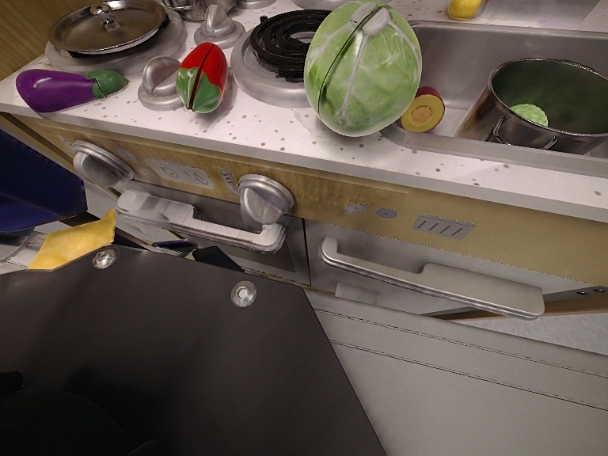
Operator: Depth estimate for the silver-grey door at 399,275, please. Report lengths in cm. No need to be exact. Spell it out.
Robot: Twenty-three centimetres
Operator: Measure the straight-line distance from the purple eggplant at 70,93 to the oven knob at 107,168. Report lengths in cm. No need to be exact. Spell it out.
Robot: Eight centimetres
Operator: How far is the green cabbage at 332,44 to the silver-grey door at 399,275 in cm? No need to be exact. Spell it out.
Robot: Twenty-one centimetres
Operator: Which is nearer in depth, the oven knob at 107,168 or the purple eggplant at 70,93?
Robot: The purple eggplant
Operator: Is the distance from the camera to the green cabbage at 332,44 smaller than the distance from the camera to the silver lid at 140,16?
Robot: Yep
